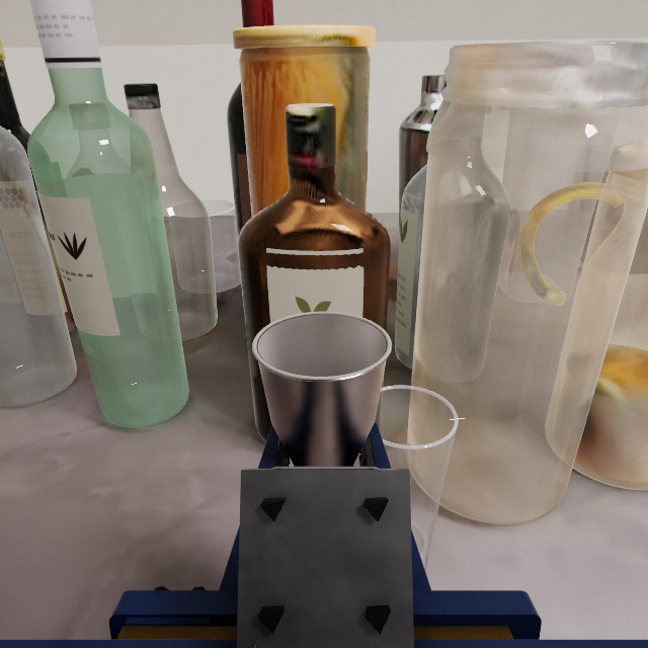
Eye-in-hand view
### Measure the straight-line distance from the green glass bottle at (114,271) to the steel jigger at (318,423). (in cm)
The segment joining the green glass bottle at (114,271) and the steel jigger at (318,423) has a length of 23.5 cm.

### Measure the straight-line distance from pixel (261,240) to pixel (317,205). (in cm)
The segment joining pixel (261,240) and pixel (317,205) has a length of 3.8 cm.

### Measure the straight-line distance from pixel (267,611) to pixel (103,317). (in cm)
The segment joining pixel (267,611) and pixel (103,317) has a length of 30.3 cm.

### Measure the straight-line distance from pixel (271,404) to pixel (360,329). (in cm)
The segment joining pixel (271,404) and pixel (360,329) has a length of 3.9 cm.

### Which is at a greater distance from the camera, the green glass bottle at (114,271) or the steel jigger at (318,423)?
Depth comparison of the green glass bottle at (114,271) and the steel jigger at (318,423): the farther is the green glass bottle.

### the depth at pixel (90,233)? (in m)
In camera coordinates, pixel (90,233) has a depth of 0.314 m.

